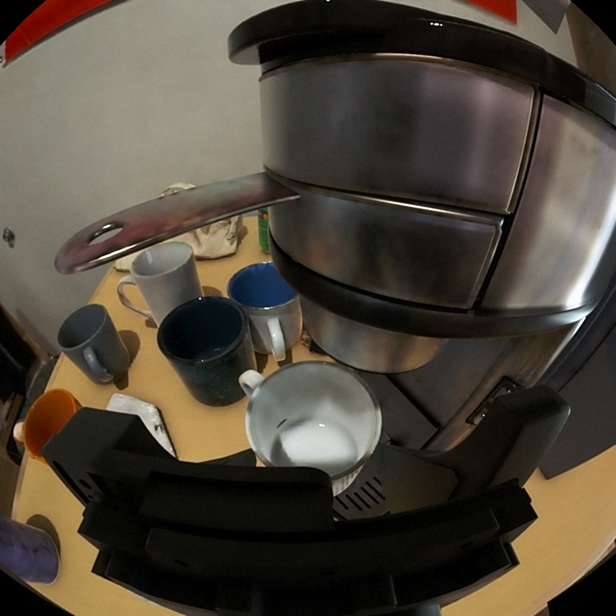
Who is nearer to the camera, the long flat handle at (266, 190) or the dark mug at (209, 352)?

The long flat handle

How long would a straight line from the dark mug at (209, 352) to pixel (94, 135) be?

0.656 m

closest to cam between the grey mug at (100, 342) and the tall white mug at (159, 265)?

The grey mug

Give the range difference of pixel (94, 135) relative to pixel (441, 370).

0.297 m

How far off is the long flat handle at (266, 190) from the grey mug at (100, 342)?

0.344 m

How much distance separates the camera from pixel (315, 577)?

0.025 m

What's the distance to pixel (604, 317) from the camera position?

0.139 m

